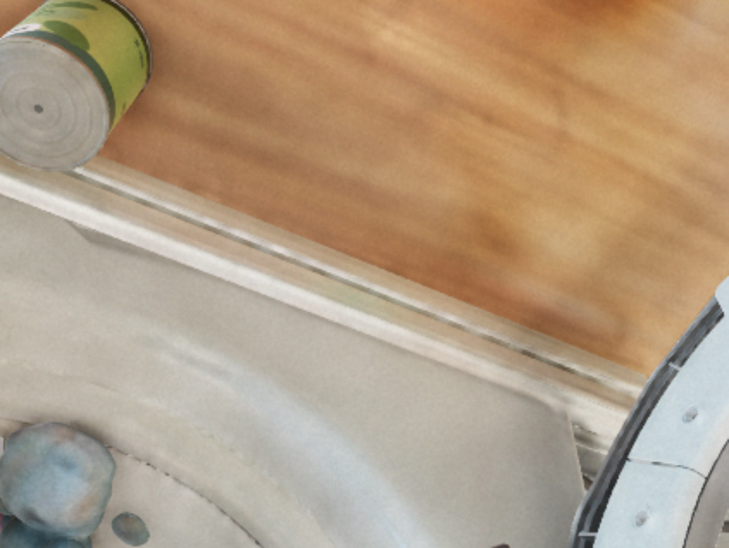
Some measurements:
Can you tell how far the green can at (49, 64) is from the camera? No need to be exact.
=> 11 inches
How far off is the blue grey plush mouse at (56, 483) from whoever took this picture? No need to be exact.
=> 11 inches
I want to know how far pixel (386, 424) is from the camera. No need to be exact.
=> 12 inches
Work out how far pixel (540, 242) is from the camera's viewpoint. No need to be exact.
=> 14 inches
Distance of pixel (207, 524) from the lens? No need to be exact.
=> 12 inches
